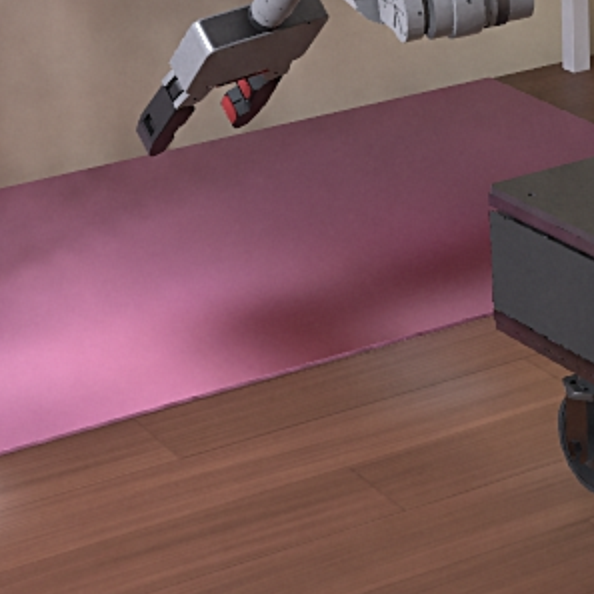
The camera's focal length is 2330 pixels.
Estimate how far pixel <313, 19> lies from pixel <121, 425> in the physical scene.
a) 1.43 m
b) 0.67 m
b)
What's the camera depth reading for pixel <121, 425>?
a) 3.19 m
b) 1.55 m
a)
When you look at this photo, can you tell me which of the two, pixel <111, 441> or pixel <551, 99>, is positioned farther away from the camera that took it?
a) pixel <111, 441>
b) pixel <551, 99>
b)
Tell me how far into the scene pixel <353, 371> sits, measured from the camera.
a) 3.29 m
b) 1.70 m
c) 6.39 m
a)
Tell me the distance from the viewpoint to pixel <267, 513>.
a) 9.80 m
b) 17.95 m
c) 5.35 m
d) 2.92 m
d)
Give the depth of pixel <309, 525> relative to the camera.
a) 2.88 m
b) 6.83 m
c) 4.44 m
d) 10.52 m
a)
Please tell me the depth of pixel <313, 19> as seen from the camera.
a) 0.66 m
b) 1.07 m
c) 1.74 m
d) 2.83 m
d)
